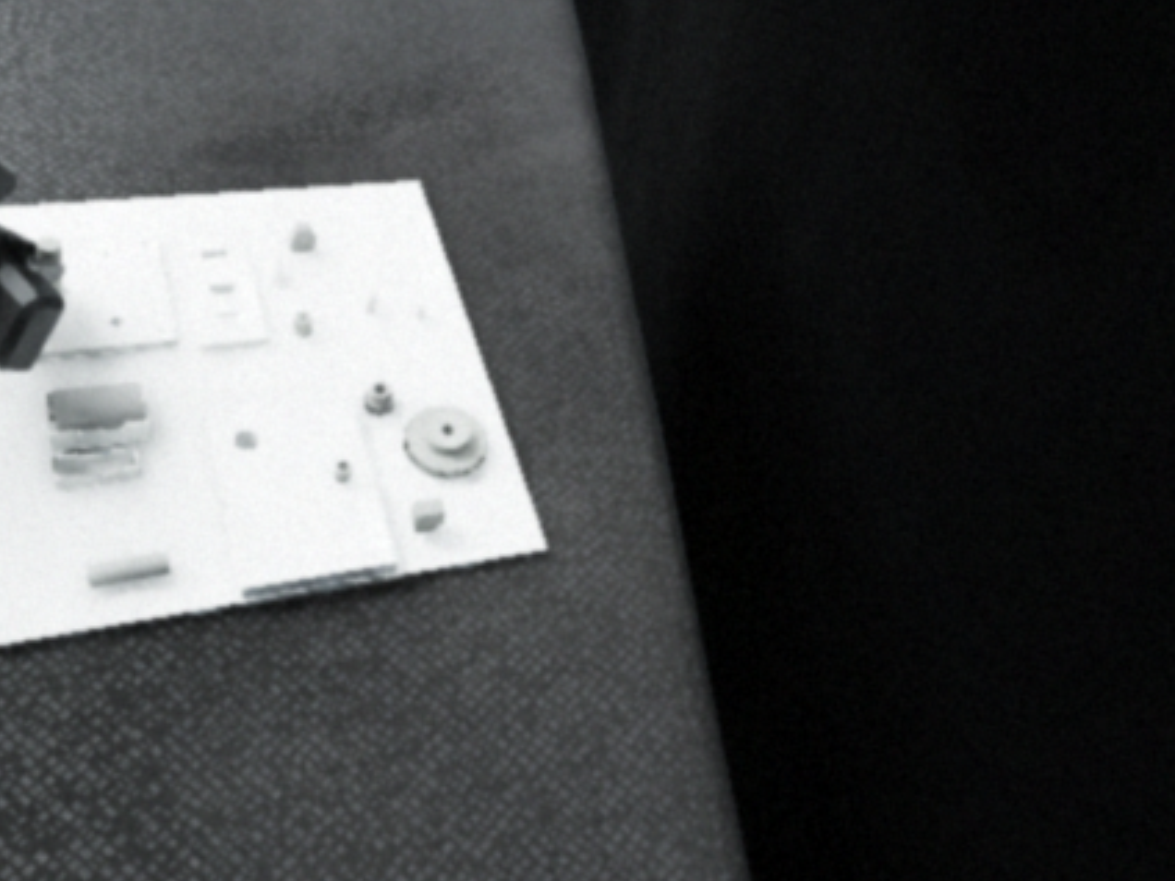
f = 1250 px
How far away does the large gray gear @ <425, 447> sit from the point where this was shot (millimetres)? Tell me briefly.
Around 923 mm.
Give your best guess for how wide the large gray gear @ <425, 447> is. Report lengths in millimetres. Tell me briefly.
Around 61 mm across.
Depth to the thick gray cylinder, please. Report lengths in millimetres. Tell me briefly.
860 mm from the camera.
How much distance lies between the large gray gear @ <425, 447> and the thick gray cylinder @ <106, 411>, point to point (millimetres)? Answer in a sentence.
I get 221 mm.
